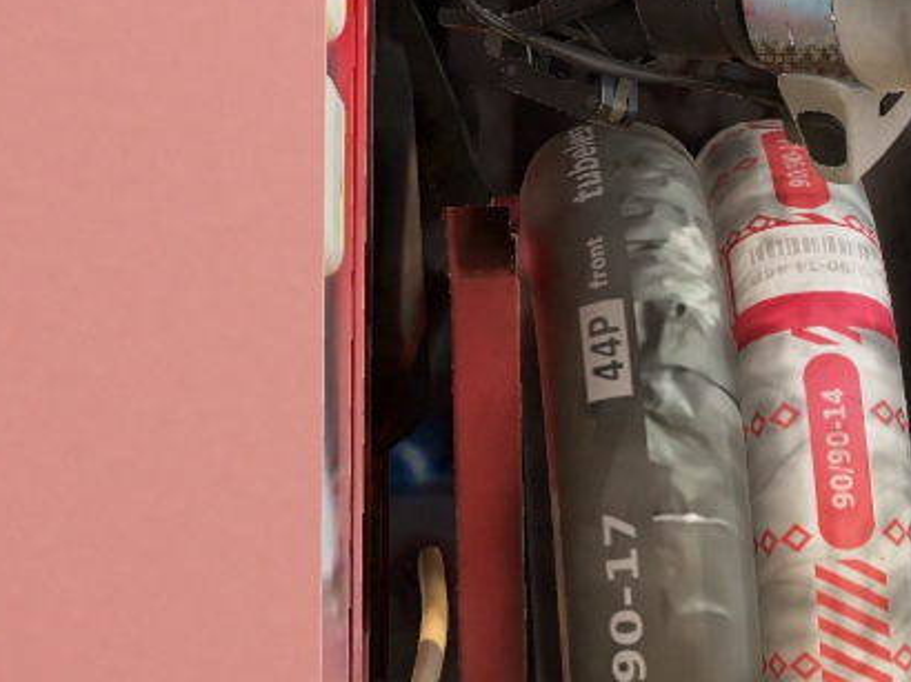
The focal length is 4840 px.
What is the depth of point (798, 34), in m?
2.01
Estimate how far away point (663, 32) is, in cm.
206.5
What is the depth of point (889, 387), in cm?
235.4
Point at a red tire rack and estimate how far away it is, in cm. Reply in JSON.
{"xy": [481, 261], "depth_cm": 237.1}
